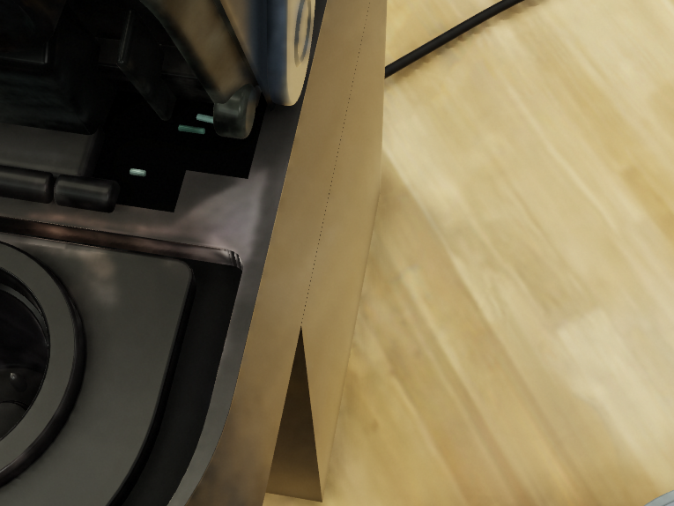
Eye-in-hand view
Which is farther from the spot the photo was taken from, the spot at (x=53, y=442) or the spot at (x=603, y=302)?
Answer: the spot at (x=603, y=302)
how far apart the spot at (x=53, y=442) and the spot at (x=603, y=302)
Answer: 14.3 inches
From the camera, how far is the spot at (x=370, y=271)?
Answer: 20.7 inches
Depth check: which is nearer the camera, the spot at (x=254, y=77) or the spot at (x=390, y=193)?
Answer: the spot at (x=254, y=77)
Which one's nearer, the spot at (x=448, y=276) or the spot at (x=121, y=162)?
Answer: the spot at (x=121, y=162)
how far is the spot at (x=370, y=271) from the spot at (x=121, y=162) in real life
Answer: 11.9 inches
